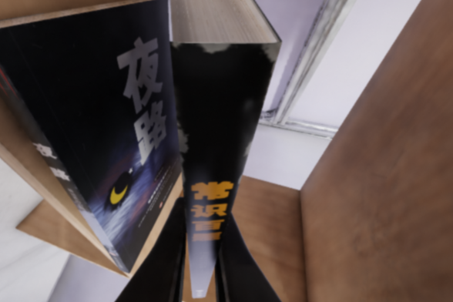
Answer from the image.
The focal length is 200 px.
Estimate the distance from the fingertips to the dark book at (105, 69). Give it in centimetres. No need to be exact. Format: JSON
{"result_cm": 9}
